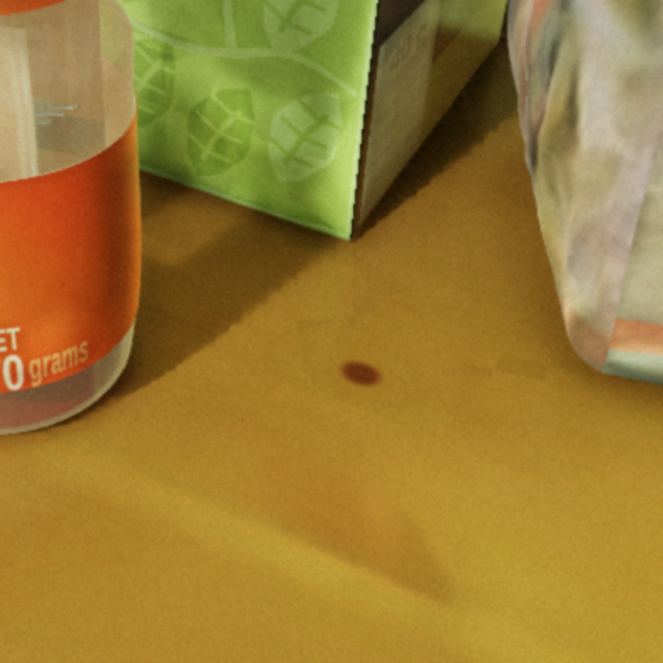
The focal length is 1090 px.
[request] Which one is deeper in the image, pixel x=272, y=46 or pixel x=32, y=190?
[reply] Pixel x=272, y=46 lies farther out.
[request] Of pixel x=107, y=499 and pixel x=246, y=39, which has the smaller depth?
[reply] Pixel x=107, y=499, it seems.
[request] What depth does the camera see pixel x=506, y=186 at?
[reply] Depth: 298 mm.
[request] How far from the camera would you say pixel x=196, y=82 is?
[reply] 260 mm from the camera.
